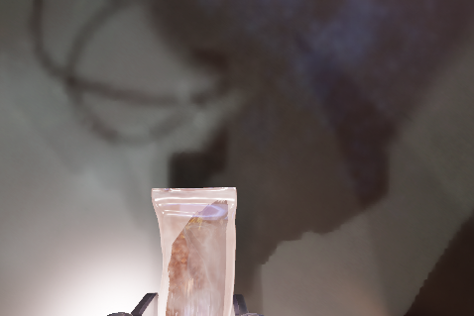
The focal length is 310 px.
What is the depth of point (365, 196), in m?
0.216
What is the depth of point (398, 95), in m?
0.216
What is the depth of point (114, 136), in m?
0.215
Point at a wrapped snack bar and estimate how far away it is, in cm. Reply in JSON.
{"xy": [194, 300], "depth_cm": 14.4}
